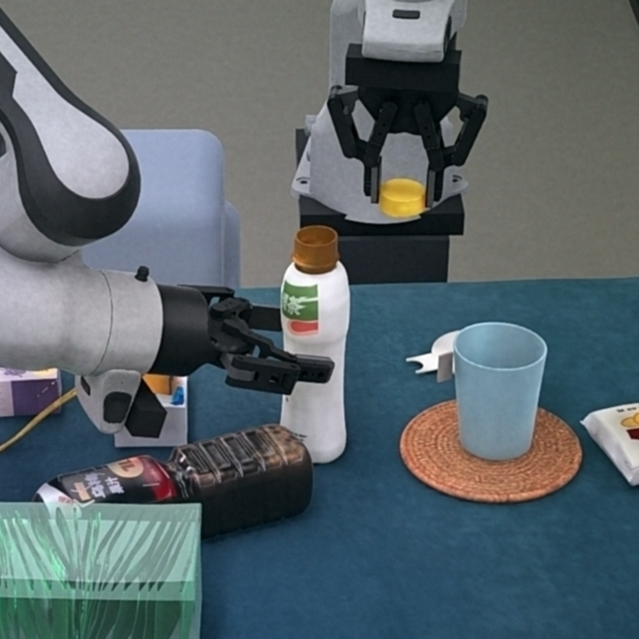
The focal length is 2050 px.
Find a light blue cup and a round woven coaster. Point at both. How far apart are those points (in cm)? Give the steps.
Light blue cup: pixel (483, 382), depth ≈ 173.1 cm
Round woven coaster: pixel (552, 436), depth ≈ 180.7 cm
Offset across the image ≈ 8.9 cm
Depth offset = 180.7 - 173.1 = 7.6 cm
Straight-line distance = √(offset across the image² + depth offset²) = √(8.9² + 7.6²) = 11.7 cm
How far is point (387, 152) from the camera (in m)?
2.10
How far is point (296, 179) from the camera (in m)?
2.20
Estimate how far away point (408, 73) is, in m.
1.62
